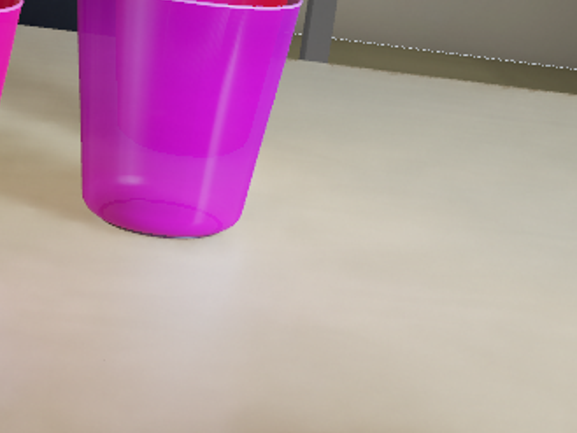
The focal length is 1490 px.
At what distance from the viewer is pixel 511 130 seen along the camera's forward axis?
0.784 metres

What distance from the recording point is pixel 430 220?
1.930 feet

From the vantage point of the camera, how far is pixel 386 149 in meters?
0.697

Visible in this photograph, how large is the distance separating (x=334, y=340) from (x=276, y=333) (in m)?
0.017

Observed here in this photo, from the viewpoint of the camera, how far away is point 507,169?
2.280 ft

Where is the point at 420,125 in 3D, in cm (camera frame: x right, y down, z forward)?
(6.7, -4.7, 76.2)

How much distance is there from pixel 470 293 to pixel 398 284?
0.082 feet

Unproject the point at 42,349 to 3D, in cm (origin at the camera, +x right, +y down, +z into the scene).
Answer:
(-6.6, 3.6, 40.2)

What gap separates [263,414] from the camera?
0.382m

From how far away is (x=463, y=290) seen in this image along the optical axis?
0.507m

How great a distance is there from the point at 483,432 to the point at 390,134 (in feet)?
1.159

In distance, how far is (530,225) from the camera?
23.74 inches

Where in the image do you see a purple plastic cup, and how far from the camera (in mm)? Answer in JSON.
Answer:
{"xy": [142, 95], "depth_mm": 487}

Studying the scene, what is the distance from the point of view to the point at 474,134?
2.497 ft
